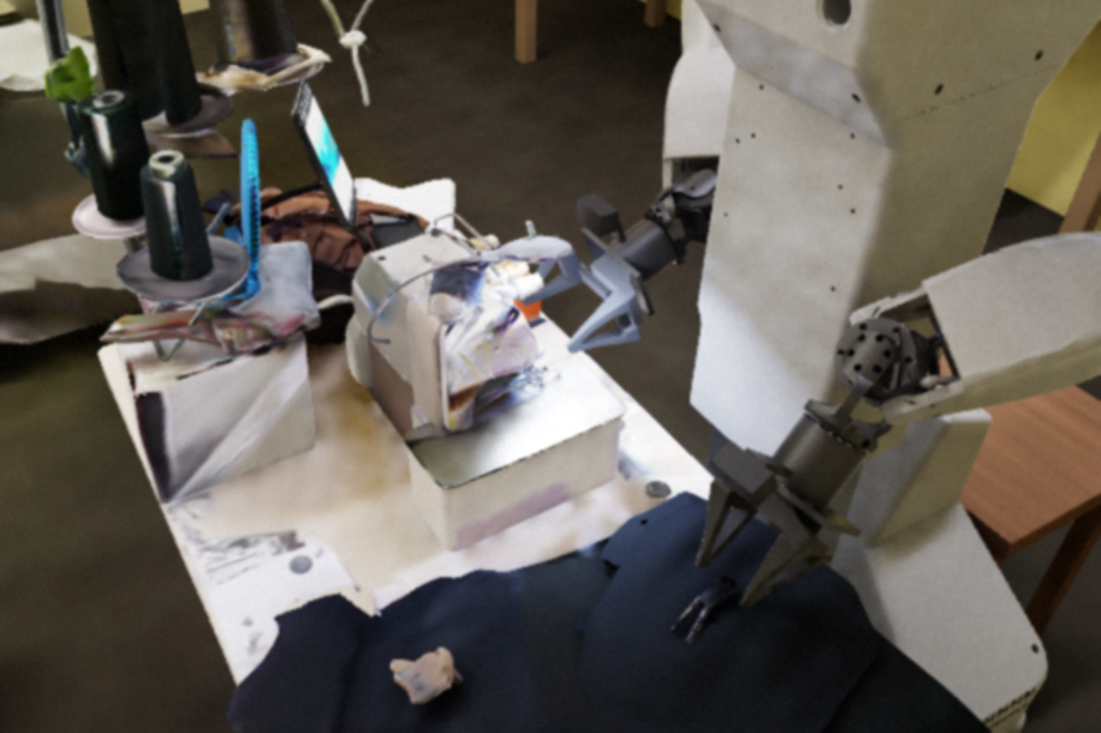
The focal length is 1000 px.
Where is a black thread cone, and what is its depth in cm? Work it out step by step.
Location: (117, 136)
Opposite edges: (105, 90), (131, 218)
Apparent size = √((131 - 105)² + (218 - 90)²) = 131 px
Physical size ≈ 11.5 cm
Depth = focal length · physical size / apparent size = 1000 · 11.5 / 131 = 87.8 cm
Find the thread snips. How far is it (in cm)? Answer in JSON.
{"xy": [701, 601], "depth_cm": 82.4}
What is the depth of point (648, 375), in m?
2.23
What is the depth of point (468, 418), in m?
0.93
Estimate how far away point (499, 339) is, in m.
0.90
